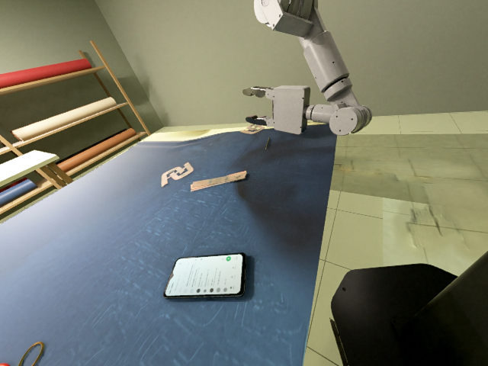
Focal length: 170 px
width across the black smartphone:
0.080 m
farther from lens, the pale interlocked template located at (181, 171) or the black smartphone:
The pale interlocked template
